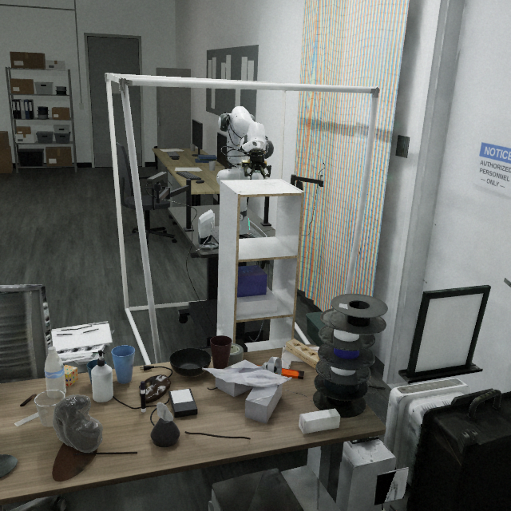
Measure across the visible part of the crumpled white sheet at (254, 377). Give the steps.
Real size ≈ 28.6 cm
Edge pixels: (214, 375), (289, 379)
Apparent size = √((289 - 214)² + (379 - 375)²) = 75 px
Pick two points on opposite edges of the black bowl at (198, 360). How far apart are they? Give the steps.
Real size ≈ 16.3 cm
Edge pixels: (170, 362), (209, 362)
Apparent size = 209 - 170 = 39 px
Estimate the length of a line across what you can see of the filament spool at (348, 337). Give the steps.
Real size ≈ 18.3 cm
Edge pixels: (320, 319), (364, 348)
Apparent size = √((364 - 320)² + (348 - 319)²) = 53 px
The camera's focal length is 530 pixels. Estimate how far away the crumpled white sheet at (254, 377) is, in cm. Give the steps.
Depth = focal length · real size / apparent size = 530 · 28.6 / 75 = 202.1 cm
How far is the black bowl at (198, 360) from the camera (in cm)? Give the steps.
Depth = focal length · real size / apparent size = 530 · 16.3 / 39 = 221.5 cm
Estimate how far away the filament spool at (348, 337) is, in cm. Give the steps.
Depth = focal length · real size / apparent size = 530 · 18.3 / 53 = 183.0 cm
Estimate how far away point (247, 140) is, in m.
2.75
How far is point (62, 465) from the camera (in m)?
1.64
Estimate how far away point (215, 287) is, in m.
4.11
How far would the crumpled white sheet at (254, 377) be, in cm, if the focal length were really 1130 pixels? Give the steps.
Depth = focal length · real size / apparent size = 1130 · 28.6 / 75 = 430.9 cm
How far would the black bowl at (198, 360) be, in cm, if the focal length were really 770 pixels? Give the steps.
Depth = focal length · real size / apparent size = 770 · 16.3 / 39 = 321.8 cm
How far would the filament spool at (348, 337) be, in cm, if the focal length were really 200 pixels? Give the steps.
Depth = focal length · real size / apparent size = 200 · 18.3 / 53 = 69.1 cm
